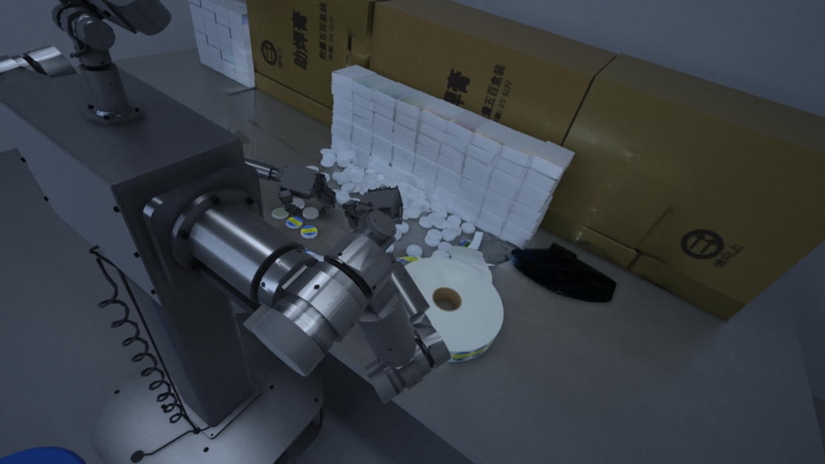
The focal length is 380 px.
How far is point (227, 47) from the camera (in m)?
1.870
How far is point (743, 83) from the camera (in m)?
1.558
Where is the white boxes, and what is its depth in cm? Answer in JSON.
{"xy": [218, 33], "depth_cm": 185.1}
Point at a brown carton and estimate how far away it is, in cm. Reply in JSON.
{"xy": [749, 208], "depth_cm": 105.2}
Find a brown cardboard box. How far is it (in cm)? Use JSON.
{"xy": [631, 258], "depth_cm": 131.0}
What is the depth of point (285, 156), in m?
1.522
